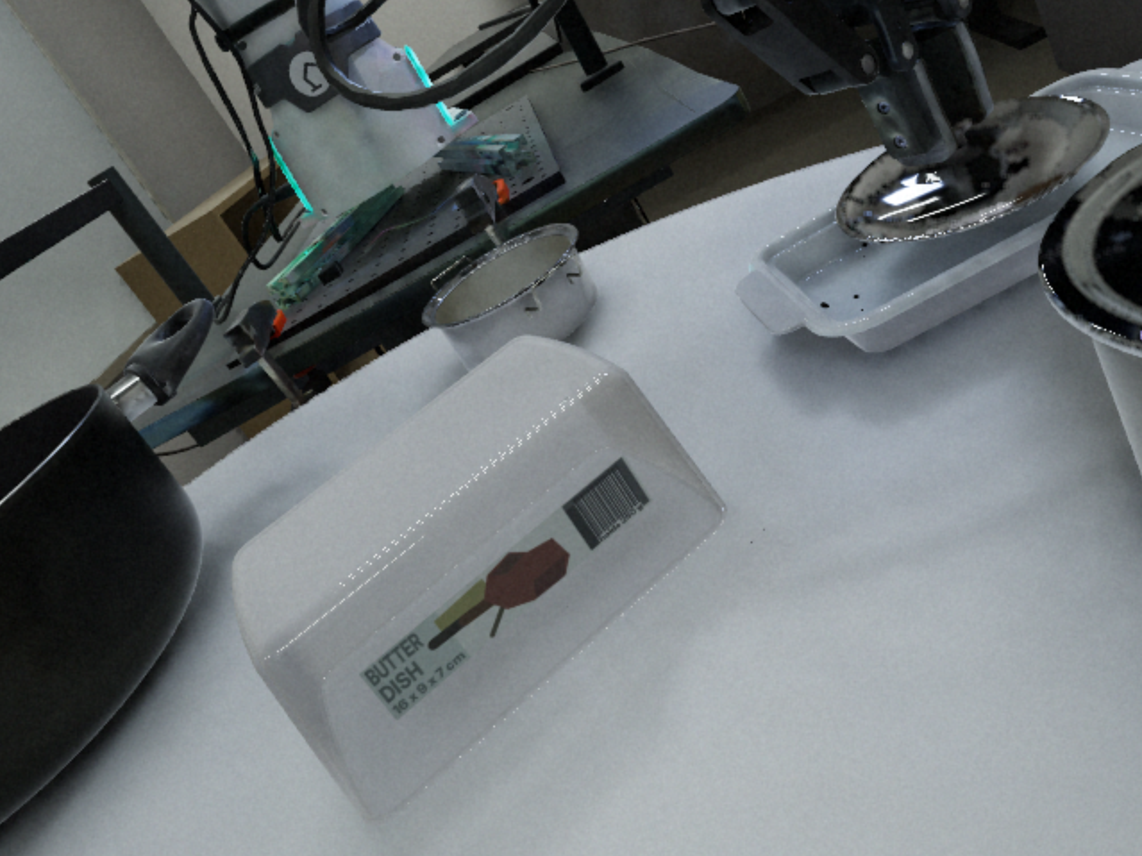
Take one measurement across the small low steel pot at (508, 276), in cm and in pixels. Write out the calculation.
Actual size ≈ 9.1 cm
Edges: (430, 327), (587, 270)
Size in pixels = √((587 - 430)² + (327 - 270)²) = 167 px
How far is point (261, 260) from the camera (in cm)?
120.4
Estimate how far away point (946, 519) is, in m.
0.232
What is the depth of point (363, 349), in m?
0.735
